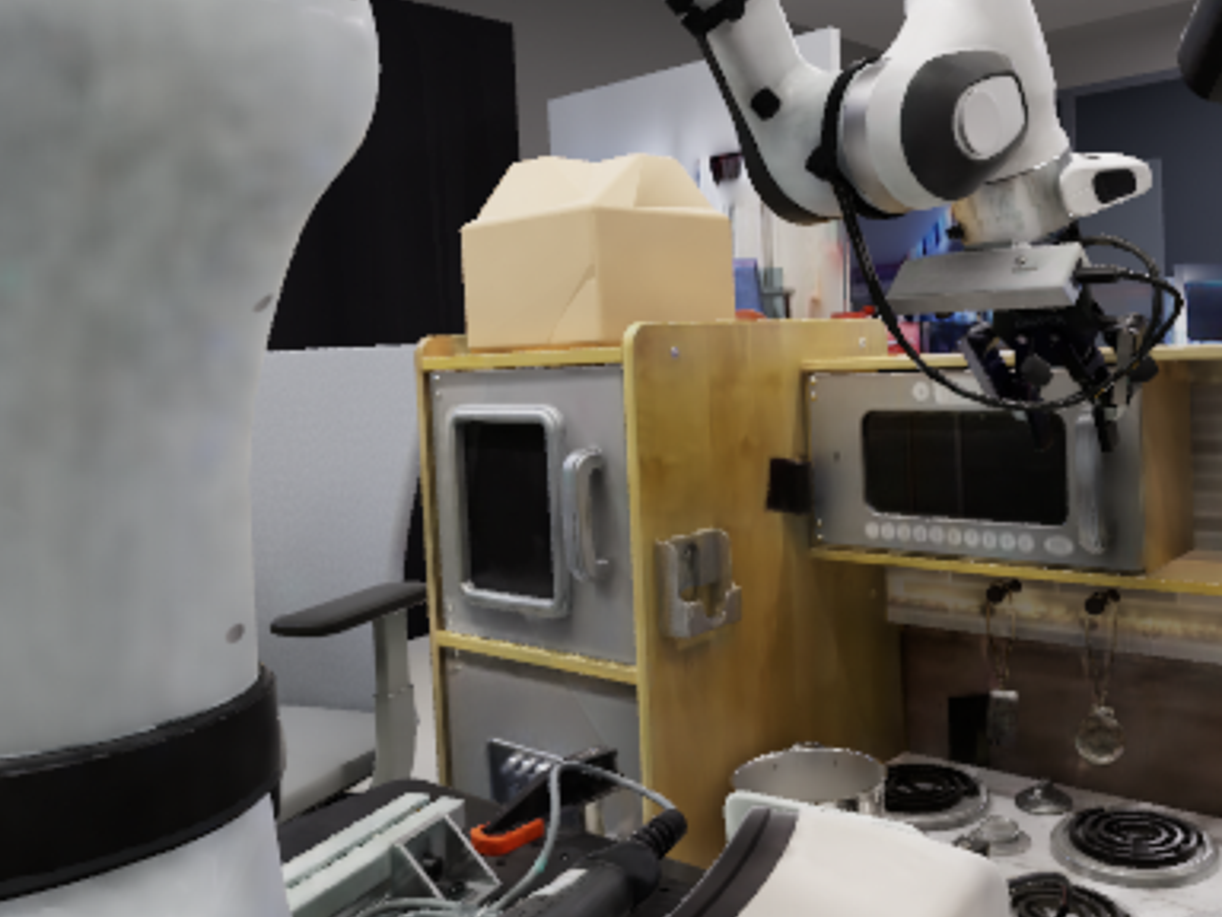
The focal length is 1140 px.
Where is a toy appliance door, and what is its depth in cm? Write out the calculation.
Pixel: (548, 447)
Edge pixels: (526, 369), (539, 649)
Apparent span = sqrt((539 - 526)**2 + (649 - 369)**2) = 280 px
Actual span ~ 24.2 cm
Distance from the camera = focal length * actual span / apparent span = 1140 * 24.2 / 280 = 98.5 cm
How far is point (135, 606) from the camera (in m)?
0.326
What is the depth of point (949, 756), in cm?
117.6
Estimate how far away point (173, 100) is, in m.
0.272
